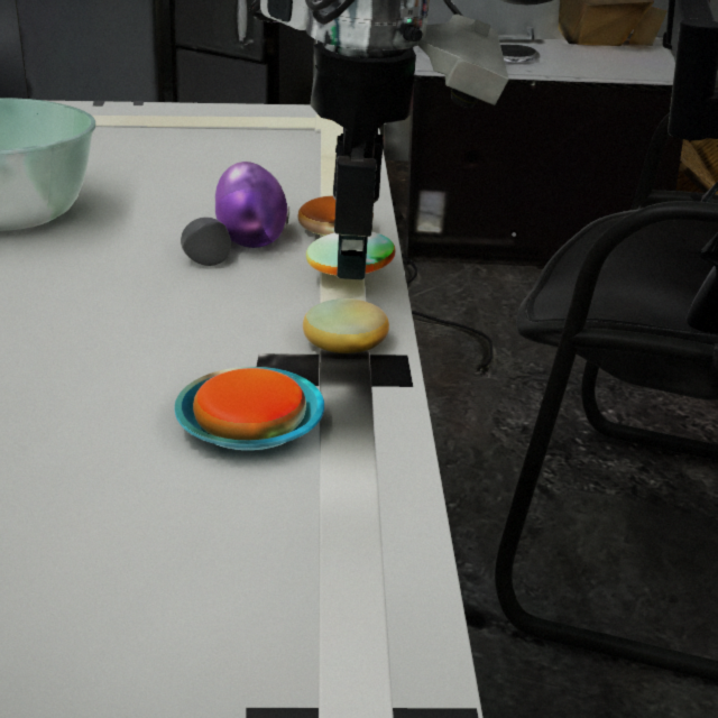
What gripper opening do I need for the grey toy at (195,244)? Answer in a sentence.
Side to side, the width of the grey toy at (195,244) is about 0.040 meters.
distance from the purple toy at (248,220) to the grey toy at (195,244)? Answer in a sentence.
The grey toy at (195,244) lies at a distance from the purple toy at (248,220) of about 0.049 meters.
